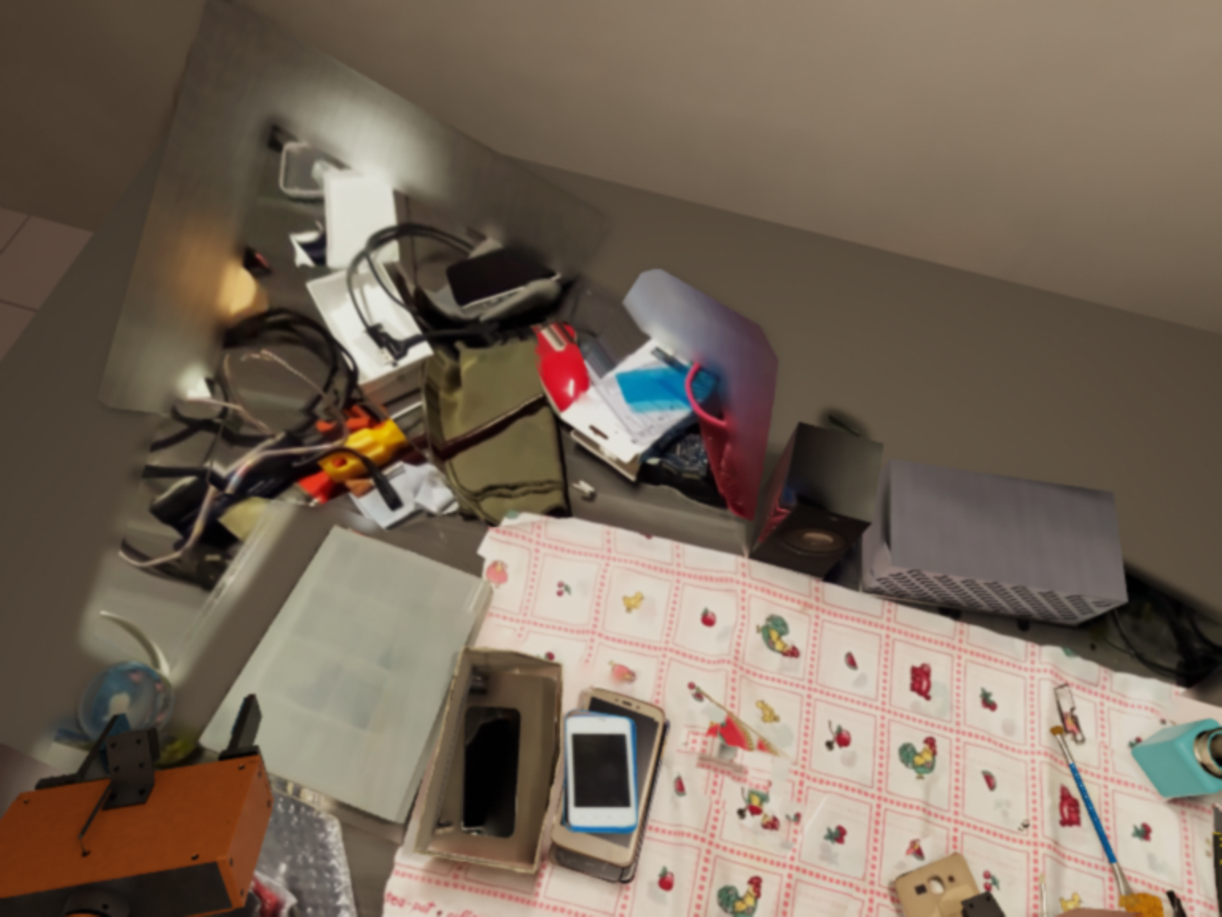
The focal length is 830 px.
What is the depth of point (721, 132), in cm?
121.3
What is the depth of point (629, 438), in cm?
94.5
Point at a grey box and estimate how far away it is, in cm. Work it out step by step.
Pixel: (1033, 522)
Opposite edges: (988, 611), (1008, 476)
Apparent span = sqrt((1008 - 988)**2 + (611 - 476)**2) = 136 px
Actual span ~ 14.8 cm
Distance = focal length * actual span / apparent span = 830 * 14.8 / 136 = 90.3 cm
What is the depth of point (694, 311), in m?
1.01
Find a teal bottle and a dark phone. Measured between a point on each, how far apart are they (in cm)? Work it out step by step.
Teal bottle: pixel (1175, 761), depth ~ 78.9 cm
Dark phone: pixel (481, 801), depth ~ 78.5 cm
Gap in the image plane ~ 66.1 cm
Depth gap = 78.9 - 78.5 = 0.4 cm
Distance = sqrt(gap in the image plane**2 + depth gap**2) = sqrt(66.1**2 + 0.4**2) = 66.1 cm
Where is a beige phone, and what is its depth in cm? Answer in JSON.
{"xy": [645, 717], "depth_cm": 80.0}
